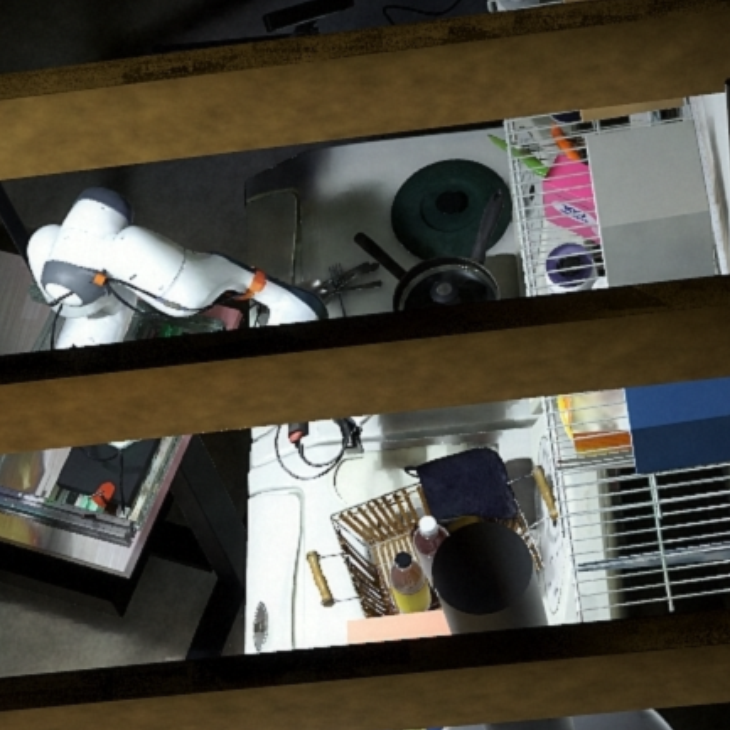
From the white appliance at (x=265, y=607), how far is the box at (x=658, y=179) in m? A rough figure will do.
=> 1.3 metres.
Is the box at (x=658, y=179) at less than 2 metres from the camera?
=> No.
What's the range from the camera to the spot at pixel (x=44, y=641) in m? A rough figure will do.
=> 5.5 metres.
